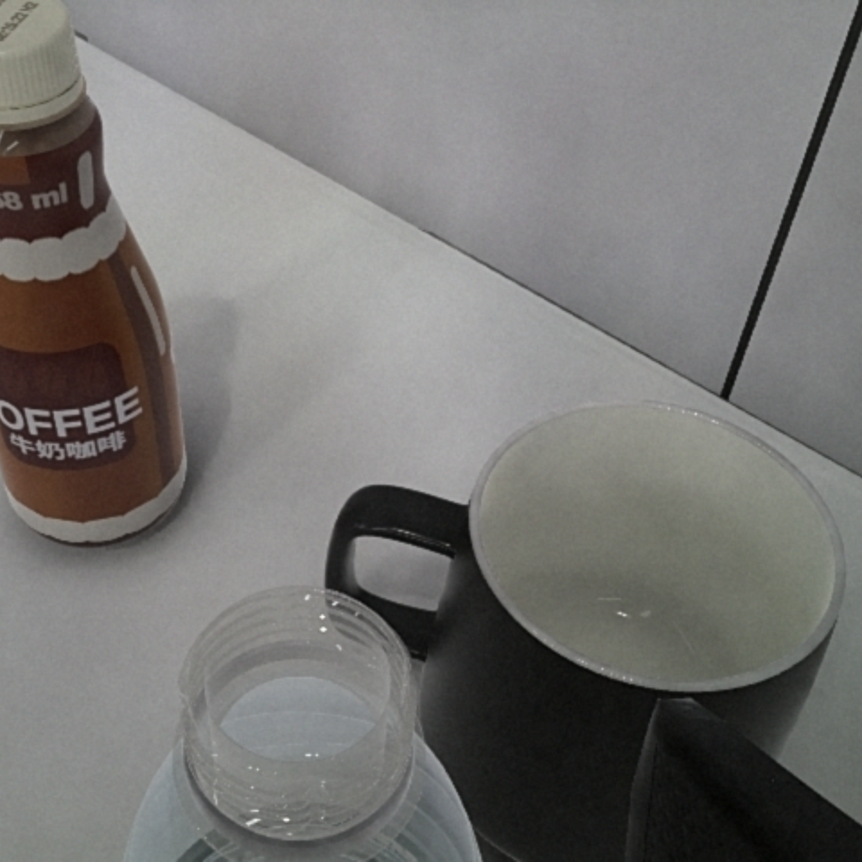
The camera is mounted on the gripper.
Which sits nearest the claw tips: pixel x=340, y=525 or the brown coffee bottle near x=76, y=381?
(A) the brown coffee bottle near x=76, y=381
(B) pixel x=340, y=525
B
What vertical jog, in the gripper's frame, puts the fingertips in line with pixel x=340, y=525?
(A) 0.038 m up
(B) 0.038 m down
B
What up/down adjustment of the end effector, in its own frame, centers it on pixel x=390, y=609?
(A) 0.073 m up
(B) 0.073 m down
B
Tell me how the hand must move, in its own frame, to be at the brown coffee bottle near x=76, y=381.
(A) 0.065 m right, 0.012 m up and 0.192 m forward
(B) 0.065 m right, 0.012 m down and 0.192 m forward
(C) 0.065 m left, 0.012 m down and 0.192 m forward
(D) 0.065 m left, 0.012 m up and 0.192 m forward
C
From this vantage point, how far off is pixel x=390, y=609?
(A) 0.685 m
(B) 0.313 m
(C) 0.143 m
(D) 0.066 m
B
